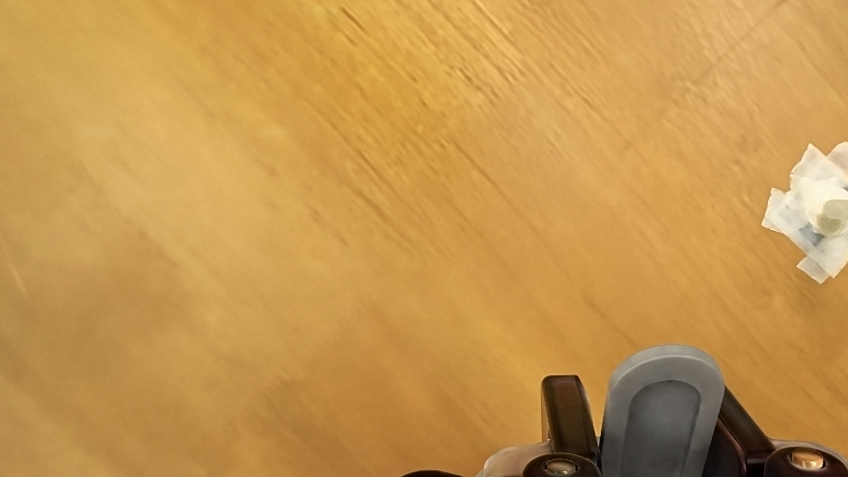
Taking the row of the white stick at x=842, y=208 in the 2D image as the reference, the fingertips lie below it.
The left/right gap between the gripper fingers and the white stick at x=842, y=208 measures 107 mm right.
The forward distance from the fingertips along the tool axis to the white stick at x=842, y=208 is 148 mm.
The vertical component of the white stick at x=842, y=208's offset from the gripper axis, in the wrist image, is 14 mm up.
